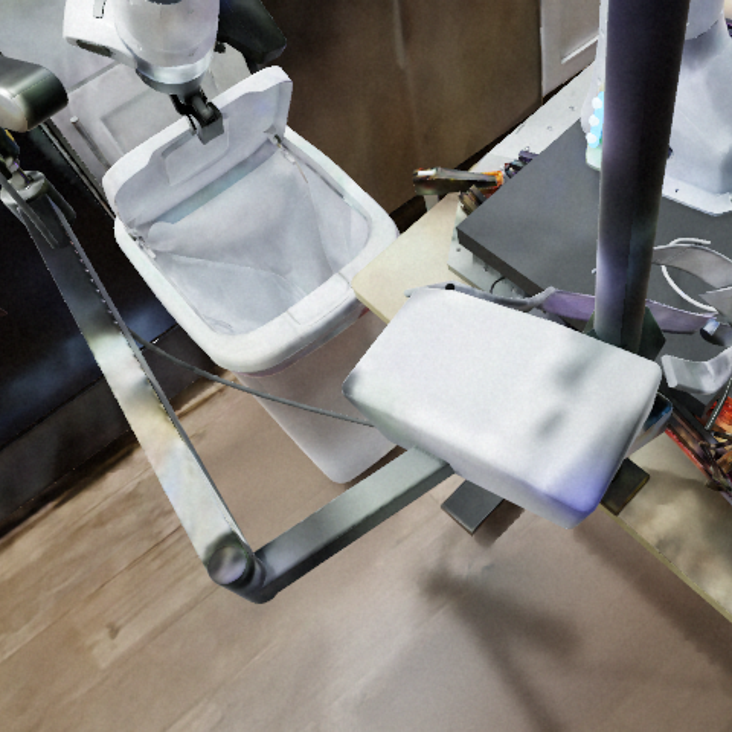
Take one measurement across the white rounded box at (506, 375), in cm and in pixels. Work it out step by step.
Actual size ≈ 16.9 cm
Endpoints: (392, 318), (644, 445)
Size in pixels = √((644 − 392)² + (445 − 318)²) = 282 px
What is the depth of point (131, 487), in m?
1.561
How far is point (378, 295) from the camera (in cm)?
83.6
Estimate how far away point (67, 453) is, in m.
1.504
